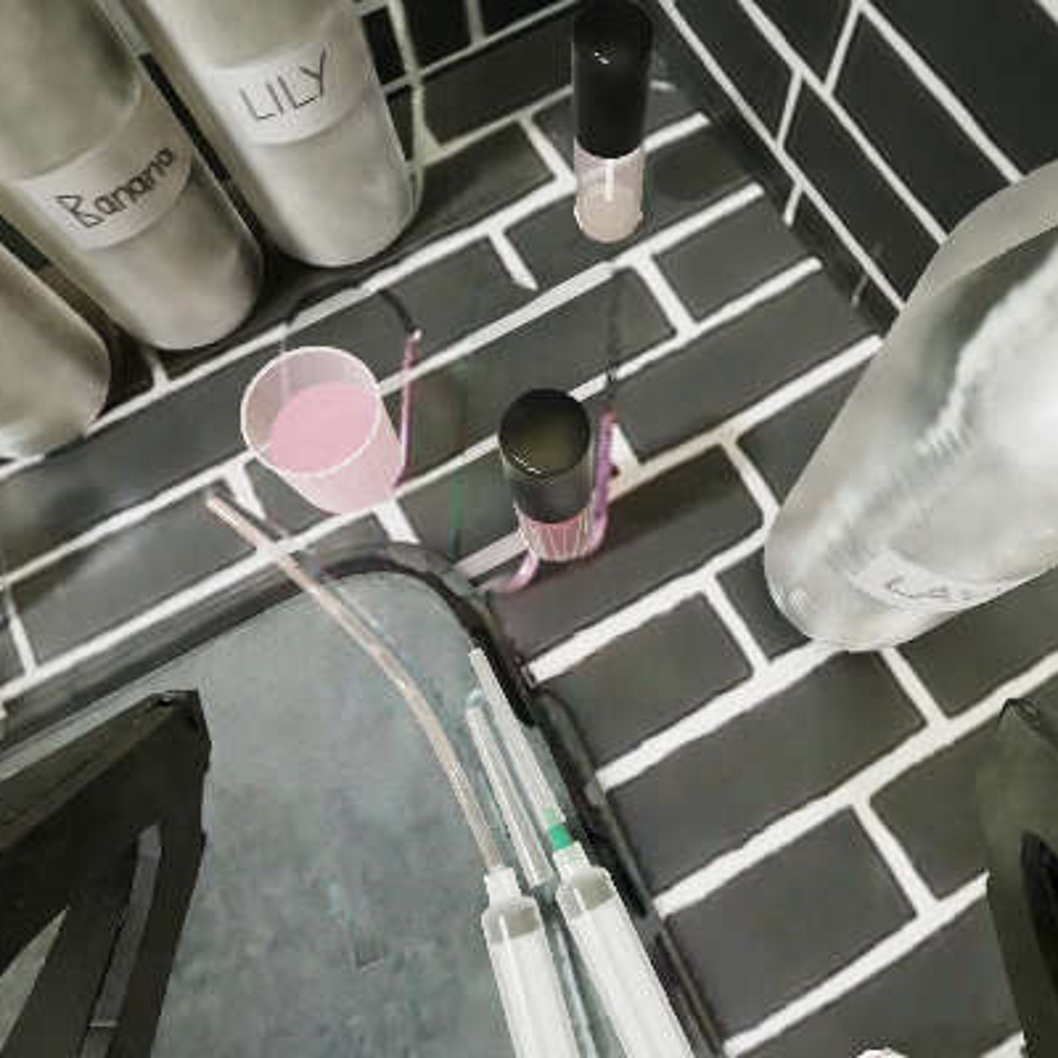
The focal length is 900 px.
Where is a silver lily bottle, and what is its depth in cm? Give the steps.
Location: (321, 162)
Endpoints: (214, 149), (367, 50)
Size in pixels = sqrt((367 - 214)^2 + (149 - 50)^2) = 182 px
Actual size ≈ 5.9 cm
Distance = focal length * actual size / size in pixels = 900 * 5.9 / 182 = 29.2 cm
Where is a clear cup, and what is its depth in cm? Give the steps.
Location: (321, 419)
Endpoints: (264, 366), (388, 490)
Size in pixels = sqrt((388 - 264)^2 + (490 - 366)^2) = 175 px
Actual size ≈ 5.9 cm
Distance = focal length * actual size / size in pixels = 900 * 5.9 / 175 = 30.3 cm
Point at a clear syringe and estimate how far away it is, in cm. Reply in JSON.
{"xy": [651, 1011], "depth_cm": 25.3}
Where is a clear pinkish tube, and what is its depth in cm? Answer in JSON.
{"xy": [234, 519], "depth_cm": 31.7}
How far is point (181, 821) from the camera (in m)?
0.096
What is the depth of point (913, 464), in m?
0.175
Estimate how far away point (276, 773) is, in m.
0.293
